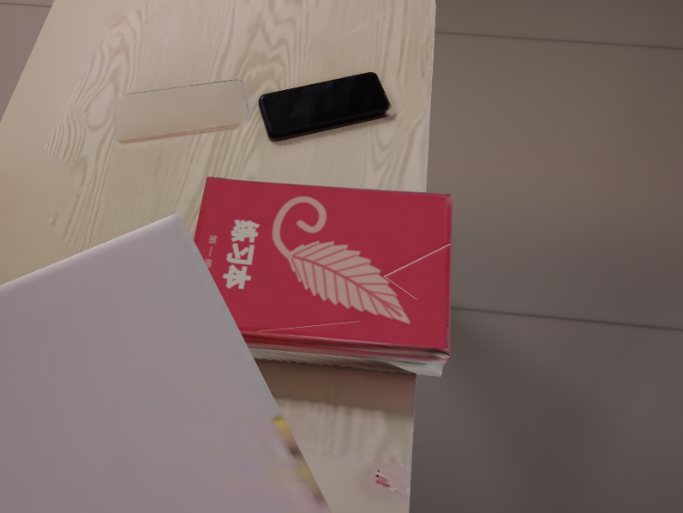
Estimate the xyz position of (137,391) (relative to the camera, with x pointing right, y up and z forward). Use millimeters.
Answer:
(-139, -92, 600)

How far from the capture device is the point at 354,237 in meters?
1.01

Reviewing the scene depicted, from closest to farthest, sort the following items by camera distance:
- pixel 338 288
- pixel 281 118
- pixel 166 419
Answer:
pixel 166 419 < pixel 338 288 < pixel 281 118

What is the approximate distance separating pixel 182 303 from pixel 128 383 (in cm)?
7.2

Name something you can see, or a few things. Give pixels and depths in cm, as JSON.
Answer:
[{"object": "black phone", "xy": [360, 99], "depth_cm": 120.7}]

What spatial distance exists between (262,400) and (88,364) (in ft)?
0.41

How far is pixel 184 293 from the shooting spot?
2.121 feet

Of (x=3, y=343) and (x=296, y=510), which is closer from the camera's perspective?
(x=296, y=510)

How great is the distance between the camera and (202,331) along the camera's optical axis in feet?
2.06

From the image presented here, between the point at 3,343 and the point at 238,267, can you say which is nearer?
the point at 3,343

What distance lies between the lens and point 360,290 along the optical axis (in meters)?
0.98

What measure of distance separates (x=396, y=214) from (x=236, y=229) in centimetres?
18.5

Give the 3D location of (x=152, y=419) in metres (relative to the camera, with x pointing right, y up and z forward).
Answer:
(-0.127, -0.109, 0.589)

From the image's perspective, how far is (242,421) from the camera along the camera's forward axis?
0.59 m

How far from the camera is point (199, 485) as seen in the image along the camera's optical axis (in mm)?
562

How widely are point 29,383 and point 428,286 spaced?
1.609 ft

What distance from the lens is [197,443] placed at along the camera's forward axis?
0.58m

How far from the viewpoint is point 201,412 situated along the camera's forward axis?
0.59 meters
